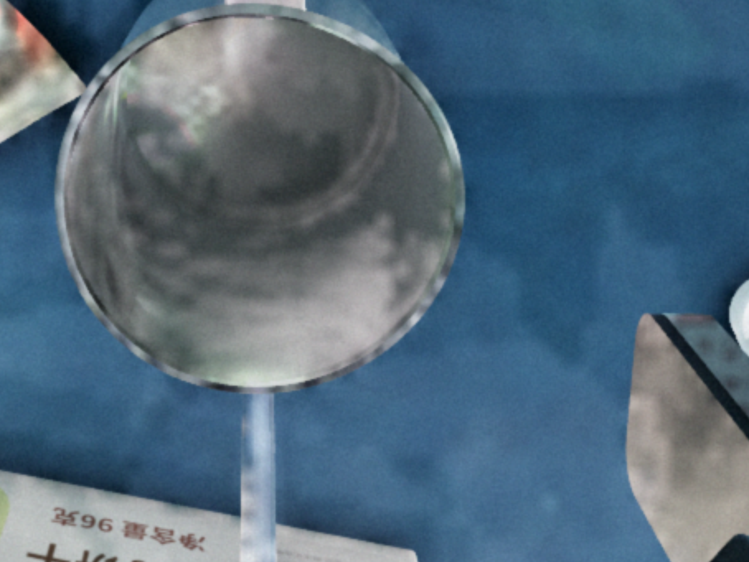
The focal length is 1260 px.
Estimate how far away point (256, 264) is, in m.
0.264
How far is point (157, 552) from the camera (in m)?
0.289
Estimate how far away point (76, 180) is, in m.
0.212
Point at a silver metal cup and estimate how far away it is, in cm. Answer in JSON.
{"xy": [215, 233], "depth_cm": 27.9}
